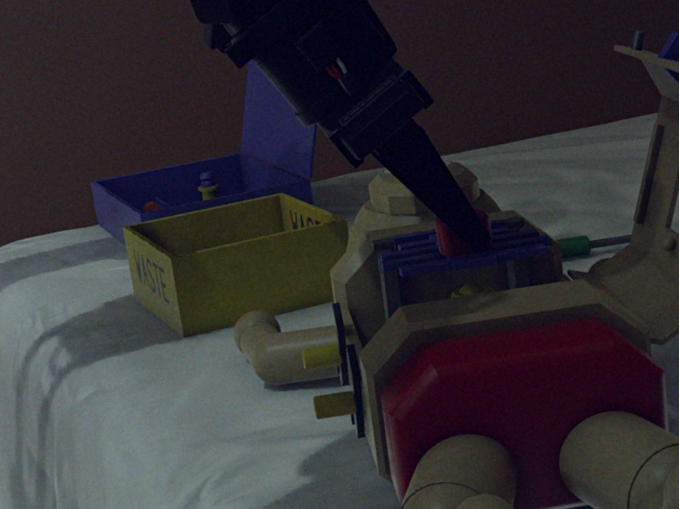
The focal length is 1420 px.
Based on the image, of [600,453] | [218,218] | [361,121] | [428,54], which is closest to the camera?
[600,453]

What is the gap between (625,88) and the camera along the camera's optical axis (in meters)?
2.44

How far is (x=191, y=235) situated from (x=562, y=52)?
56.55 inches

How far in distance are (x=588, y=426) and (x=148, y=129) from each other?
5.284 ft

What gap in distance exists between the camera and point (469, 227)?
702 mm

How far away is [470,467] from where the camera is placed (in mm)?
577

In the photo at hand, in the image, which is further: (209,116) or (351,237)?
(209,116)

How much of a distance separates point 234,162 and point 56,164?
0.79 meters

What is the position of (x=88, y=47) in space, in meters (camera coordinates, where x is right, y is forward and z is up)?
(-0.368, 2.087, 0.305)

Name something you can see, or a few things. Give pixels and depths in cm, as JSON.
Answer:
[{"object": "ribs", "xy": [443, 242], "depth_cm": 71.6}, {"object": "waste tub", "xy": [169, 267], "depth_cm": 94.8}]

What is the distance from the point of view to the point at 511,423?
1.987 feet

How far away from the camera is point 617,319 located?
0.64m

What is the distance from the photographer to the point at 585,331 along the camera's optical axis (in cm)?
61.7

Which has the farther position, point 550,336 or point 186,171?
point 186,171

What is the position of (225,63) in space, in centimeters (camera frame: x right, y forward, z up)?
(-17.3, 216.9, 29.1)

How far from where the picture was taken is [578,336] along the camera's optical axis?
2.008 ft

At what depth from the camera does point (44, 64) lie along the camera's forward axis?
206.8 cm

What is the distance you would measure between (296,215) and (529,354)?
484 millimetres
